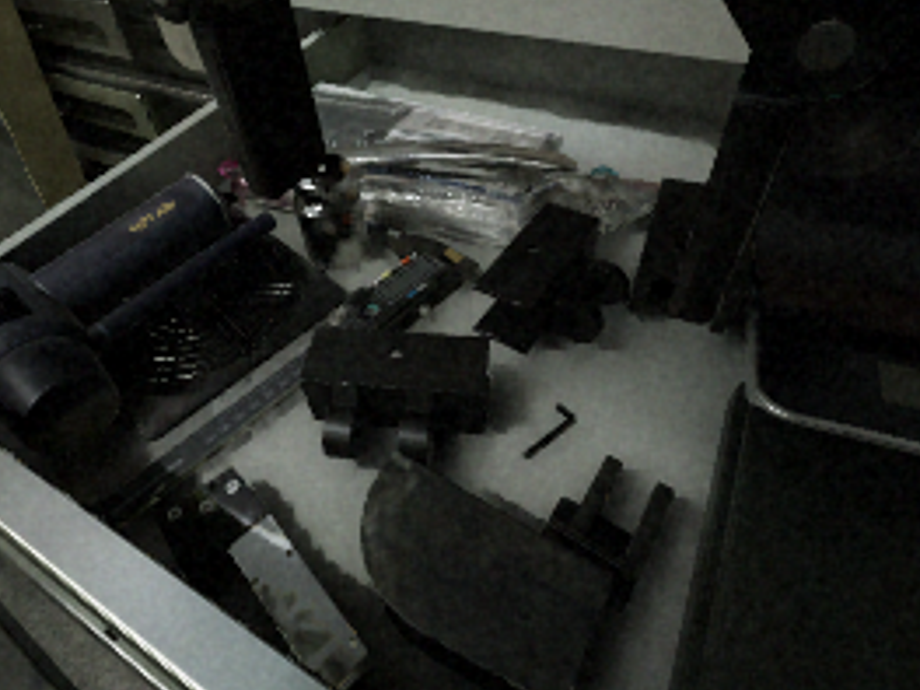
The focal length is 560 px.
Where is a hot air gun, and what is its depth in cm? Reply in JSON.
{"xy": [50, 383], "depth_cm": 22.8}
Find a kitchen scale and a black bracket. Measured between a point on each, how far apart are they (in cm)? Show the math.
Kitchen scale: at (914, 316), depth: about 22.6 cm
Black bracket: at (418, 401), depth: about 23.3 cm
Offset across the image: about 20.2 cm
Depth offset = 23.3 - 22.6 = 0.7 cm
Total distance = sqrt(offset across the image^2 + depth offset^2) = sqrt(20.2^2 + 0.7^2) = 20.2 cm
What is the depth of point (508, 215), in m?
0.32
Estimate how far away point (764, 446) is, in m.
0.20
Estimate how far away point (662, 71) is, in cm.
39.7
